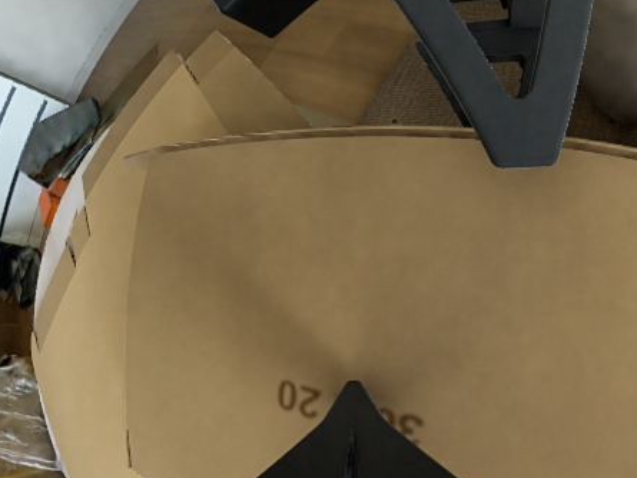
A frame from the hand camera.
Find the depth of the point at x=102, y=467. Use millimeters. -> 276
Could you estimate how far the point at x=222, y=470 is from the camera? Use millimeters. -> 135
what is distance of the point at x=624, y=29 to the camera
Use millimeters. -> 277
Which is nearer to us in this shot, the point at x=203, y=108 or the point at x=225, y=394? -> point at x=225, y=394
